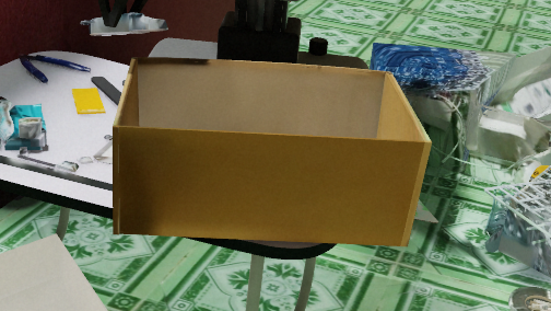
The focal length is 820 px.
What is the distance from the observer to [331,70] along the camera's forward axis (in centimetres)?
96.9

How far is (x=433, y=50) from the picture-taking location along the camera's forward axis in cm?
189.3

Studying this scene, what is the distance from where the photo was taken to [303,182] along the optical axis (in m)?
0.809

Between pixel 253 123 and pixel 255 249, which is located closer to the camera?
pixel 255 249

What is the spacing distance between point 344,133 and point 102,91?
0.370m

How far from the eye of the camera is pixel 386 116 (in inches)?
37.59

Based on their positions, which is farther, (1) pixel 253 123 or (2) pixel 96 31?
(1) pixel 253 123

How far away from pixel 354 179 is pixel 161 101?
280 millimetres

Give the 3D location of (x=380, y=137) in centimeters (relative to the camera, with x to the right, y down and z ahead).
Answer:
(12.6, -2.2, 97.8)

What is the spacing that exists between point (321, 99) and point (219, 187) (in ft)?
0.753

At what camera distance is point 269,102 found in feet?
3.215

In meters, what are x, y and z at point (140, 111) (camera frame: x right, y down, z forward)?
(-0.160, -0.053, 0.970)

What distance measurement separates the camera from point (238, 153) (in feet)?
2.597

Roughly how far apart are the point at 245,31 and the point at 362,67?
0.278 m

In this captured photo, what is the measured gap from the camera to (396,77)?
1.783m

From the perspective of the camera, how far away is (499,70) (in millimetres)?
1813

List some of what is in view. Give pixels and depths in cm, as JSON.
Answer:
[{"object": "open brown cardboard box", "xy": [311, 172], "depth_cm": 80.5}]

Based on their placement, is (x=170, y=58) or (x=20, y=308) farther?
(x=20, y=308)
